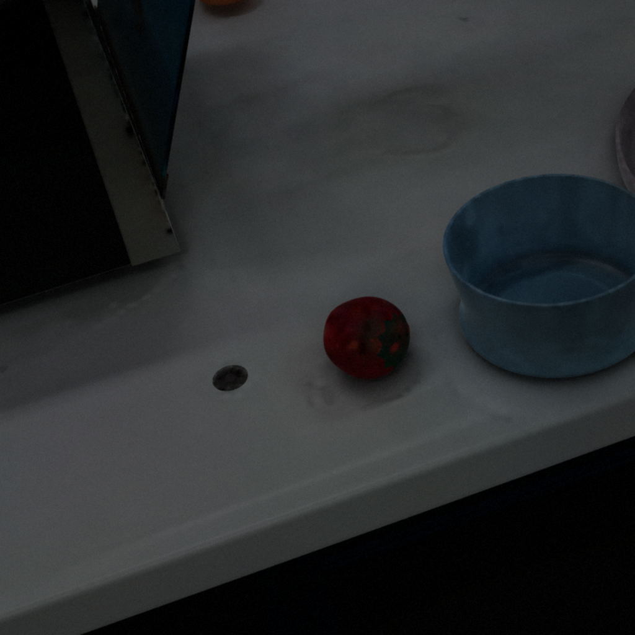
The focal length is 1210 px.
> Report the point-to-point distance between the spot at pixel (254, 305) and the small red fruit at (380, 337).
As the crow flies, the spot at pixel (254, 305) to the small red fruit at (380, 337) is 11.6 centimeters.
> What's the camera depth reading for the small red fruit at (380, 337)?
Looking through the camera, the small red fruit at (380, 337) is about 64.4 centimeters away.
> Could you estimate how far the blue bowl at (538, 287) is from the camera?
The camera's distance to the blue bowl at (538, 287) comes out to 69.5 centimeters.
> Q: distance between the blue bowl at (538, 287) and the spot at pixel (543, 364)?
Straight-line distance, the blue bowl at (538, 287) to the spot at pixel (543, 364): 7.2 centimeters.
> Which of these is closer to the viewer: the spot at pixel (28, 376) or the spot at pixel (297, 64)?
From the camera's viewpoint, the closer of the spot at pixel (28, 376) and the spot at pixel (297, 64) is the spot at pixel (28, 376).
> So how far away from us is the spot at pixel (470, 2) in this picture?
The spot at pixel (470, 2) is at a depth of 97.2 centimeters.
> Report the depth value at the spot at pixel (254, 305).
The distance between the lens and the spot at pixel (254, 305) is 73.3 centimeters.
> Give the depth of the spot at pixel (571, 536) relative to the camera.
The spot at pixel (571, 536) has a depth from the camera of 127.4 centimeters.
